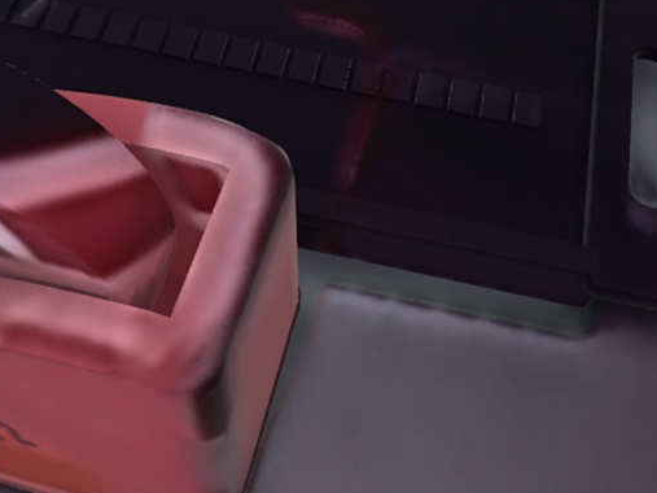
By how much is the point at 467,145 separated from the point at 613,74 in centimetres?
6.0

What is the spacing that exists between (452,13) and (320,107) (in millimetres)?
67

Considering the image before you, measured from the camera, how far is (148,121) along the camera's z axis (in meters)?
0.167

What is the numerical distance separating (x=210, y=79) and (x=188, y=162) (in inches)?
4.50

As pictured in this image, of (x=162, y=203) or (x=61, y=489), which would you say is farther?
(x=61, y=489)

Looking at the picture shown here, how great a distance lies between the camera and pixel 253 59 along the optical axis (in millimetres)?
276

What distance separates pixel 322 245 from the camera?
0.255m

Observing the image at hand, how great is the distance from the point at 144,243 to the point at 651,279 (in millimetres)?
160

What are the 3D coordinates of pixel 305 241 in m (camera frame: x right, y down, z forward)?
(-0.008, -0.001, 0.255)

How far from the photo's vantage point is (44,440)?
0.178 m

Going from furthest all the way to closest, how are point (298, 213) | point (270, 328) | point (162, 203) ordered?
point (298, 213)
point (270, 328)
point (162, 203)

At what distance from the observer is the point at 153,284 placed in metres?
0.165

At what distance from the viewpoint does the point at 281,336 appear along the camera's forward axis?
22.3 cm

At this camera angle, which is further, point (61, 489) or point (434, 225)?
point (434, 225)

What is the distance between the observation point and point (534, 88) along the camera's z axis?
280 millimetres

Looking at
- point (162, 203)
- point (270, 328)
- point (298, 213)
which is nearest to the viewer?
point (162, 203)

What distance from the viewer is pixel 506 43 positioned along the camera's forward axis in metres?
0.290

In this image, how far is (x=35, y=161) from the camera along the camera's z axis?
0.134 metres

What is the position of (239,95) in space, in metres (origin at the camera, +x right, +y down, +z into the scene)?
(-0.032, -0.052, 0.269)

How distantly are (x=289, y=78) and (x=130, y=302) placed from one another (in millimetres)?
140

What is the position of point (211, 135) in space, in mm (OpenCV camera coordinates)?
(-25, -24, 165)

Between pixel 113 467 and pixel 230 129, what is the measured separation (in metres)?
0.086
